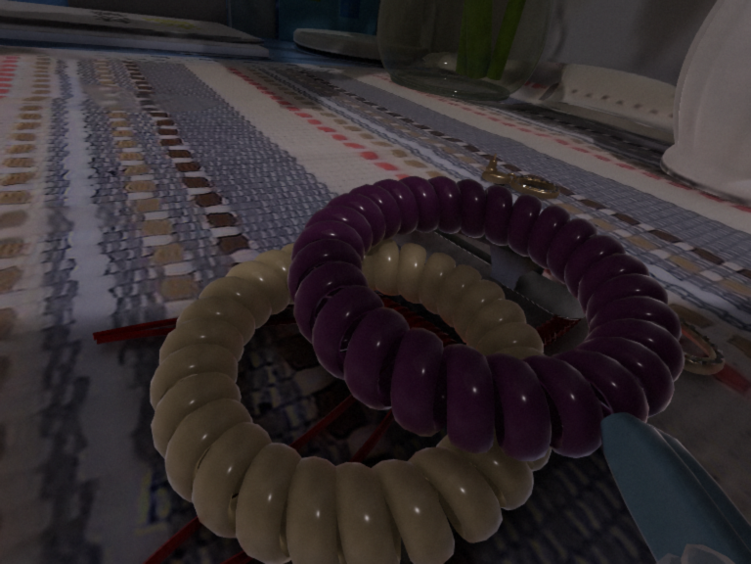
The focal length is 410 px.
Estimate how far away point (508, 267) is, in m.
0.08
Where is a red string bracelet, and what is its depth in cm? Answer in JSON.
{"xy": [123, 331], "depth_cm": 6.5}
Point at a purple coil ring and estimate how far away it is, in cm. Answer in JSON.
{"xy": [350, 313], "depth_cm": 4.4}
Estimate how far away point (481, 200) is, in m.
0.07
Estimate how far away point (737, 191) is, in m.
0.17
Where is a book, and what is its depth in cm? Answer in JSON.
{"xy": [164, 29], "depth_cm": 35.3}
